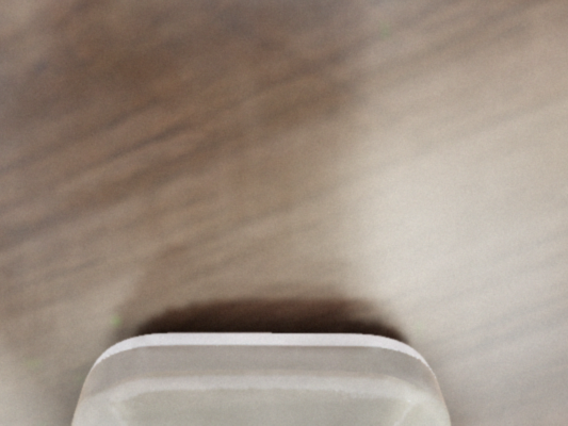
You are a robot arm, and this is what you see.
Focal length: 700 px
### Tell me the distance from the viewpoint to the surface at [53, 423].
0.106 metres.

### I want to know how far the surface at [191, 10] is from the camera.
0.086 metres.

### Tell me the distance from the viewpoint to the surface at [20, 350].
0.102 metres, roughly.

### The surface at [476, 359] — depth?
I'd say 0.105 metres.

### Along the viewing direction, how far away is the surface at [473, 46]?
Maybe 0.089 metres.

### the depth at the surface at [69, 33]?
Maybe 0.087 metres.

### Let me know the depth of the surface at [7, 299].
It's roughly 0.099 metres from the lens.

### In the actual world, the surface at [473, 46] is how far from the surface at [53, 423]?
Roughly 0.082 metres.

